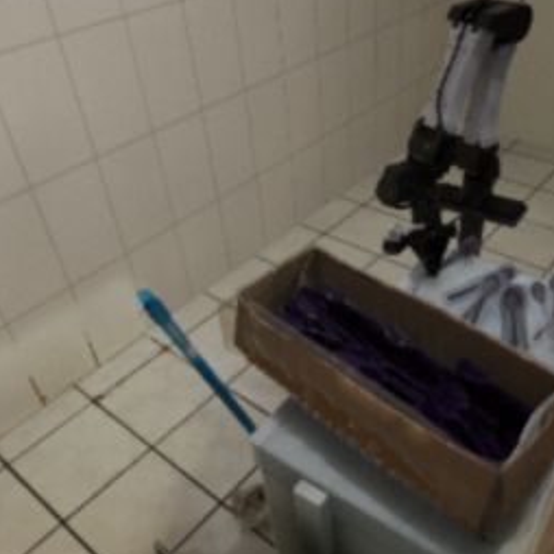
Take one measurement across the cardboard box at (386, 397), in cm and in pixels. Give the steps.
True span ≈ 24.5 cm
Endpoints: (359, 448), (436, 305)
Span in pixels = √((436 − 359)² + (448 − 305)²) = 162 px
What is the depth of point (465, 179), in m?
1.243
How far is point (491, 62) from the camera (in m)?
1.073
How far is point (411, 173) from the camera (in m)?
1.074
